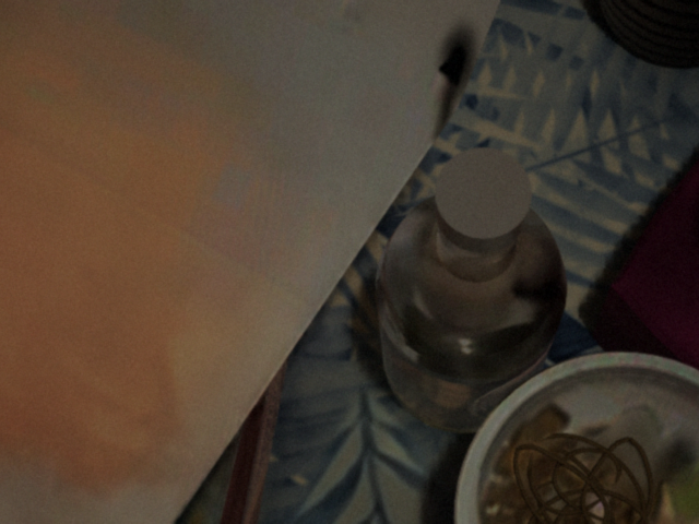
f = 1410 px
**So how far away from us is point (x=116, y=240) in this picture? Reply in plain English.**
The range from the camera to point (x=116, y=240) is 49.5 cm.

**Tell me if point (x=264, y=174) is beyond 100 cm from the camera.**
Nope

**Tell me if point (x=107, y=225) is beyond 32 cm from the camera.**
Yep

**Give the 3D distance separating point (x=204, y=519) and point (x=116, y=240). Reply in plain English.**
In the real scene, point (x=204, y=519) and point (x=116, y=240) are separated by 10.1 cm, point to point.

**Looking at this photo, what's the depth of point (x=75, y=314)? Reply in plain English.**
The distance from the camera to point (x=75, y=314) is 48.8 cm.

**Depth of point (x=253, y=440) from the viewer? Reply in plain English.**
From the viewpoint of this photo, point (x=253, y=440) is 55.3 cm away.

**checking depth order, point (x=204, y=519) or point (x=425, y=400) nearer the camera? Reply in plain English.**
Of the two, point (x=204, y=519) and point (x=425, y=400), the one nearest the camera is point (x=204, y=519).

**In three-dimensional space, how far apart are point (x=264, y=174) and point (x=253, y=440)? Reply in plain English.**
The estimated distance from point (x=253, y=440) to point (x=264, y=174) is 11.5 cm.

